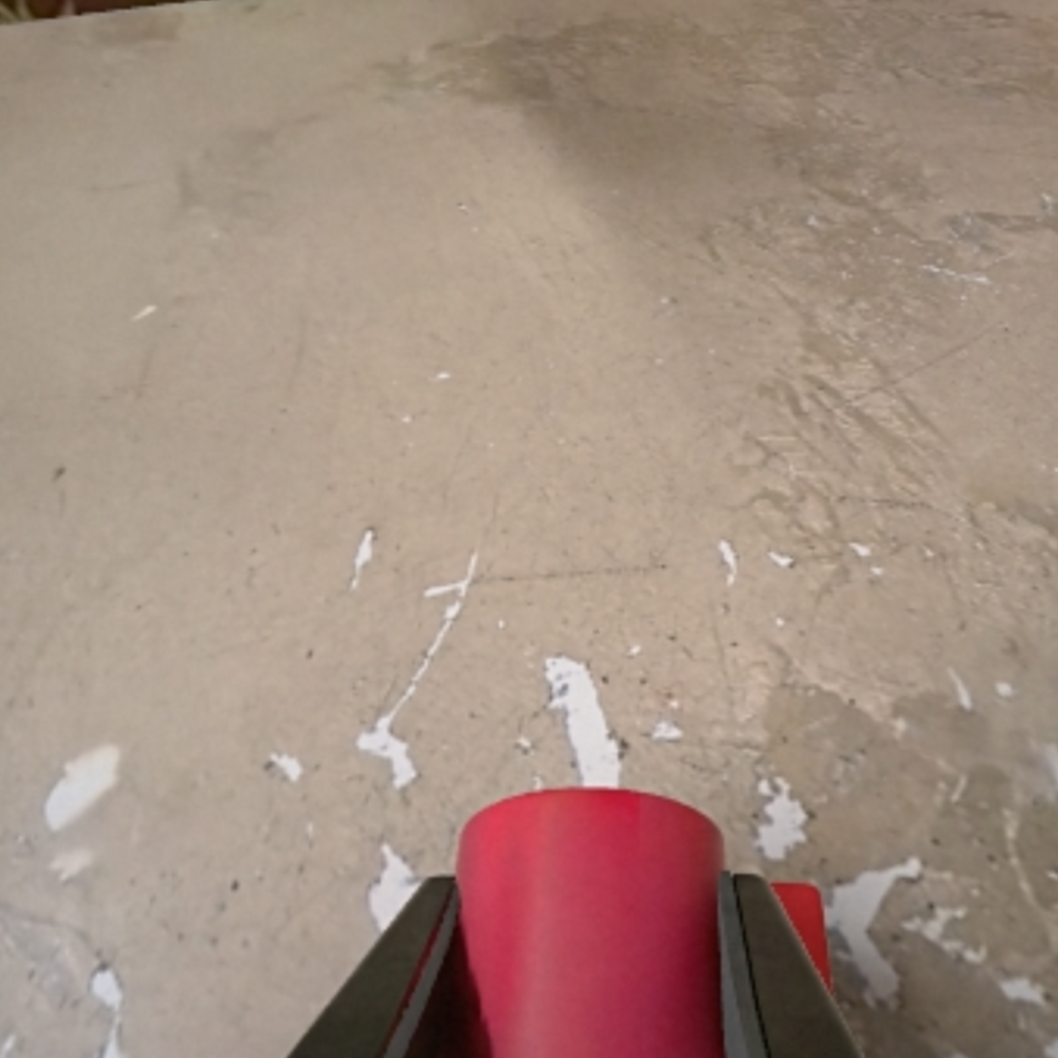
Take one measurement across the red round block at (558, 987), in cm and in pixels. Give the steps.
Real span ≈ 2.5 cm
Edges: (449, 987), (720, 987)
Span in pixels = 720 − 449 = 271 px
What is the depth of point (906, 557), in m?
0.213
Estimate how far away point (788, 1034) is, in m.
0.067
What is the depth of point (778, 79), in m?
0.399
